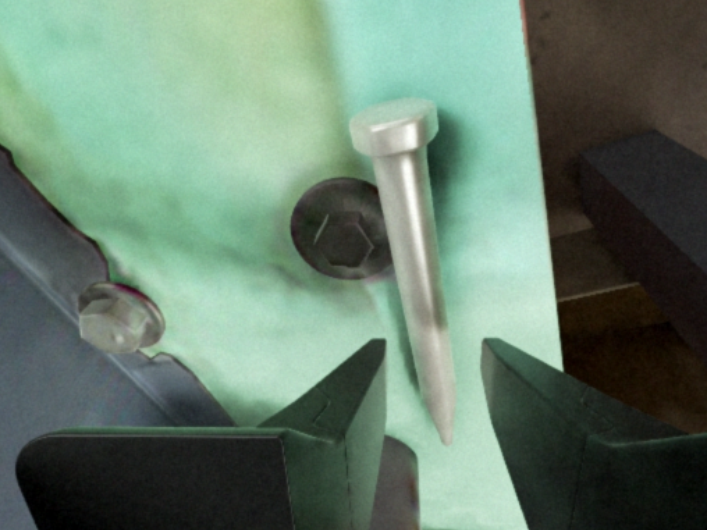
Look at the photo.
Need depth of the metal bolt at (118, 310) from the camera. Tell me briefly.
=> Close to 13.0 centimetres.
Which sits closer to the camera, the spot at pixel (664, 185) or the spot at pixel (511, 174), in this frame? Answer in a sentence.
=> Pretty sure it's the spot at pixel (511, 174).
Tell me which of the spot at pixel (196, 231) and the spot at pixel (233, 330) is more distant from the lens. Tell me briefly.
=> The spot at pixel (233, 330), I'd say.
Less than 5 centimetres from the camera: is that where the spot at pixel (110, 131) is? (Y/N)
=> N
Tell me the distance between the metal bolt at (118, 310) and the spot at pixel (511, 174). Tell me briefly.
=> About 12.1 centimetres, straight-line.
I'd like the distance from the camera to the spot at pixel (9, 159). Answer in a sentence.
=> The spot at pixel (9, 159) sits about 11.3 centimetres away.
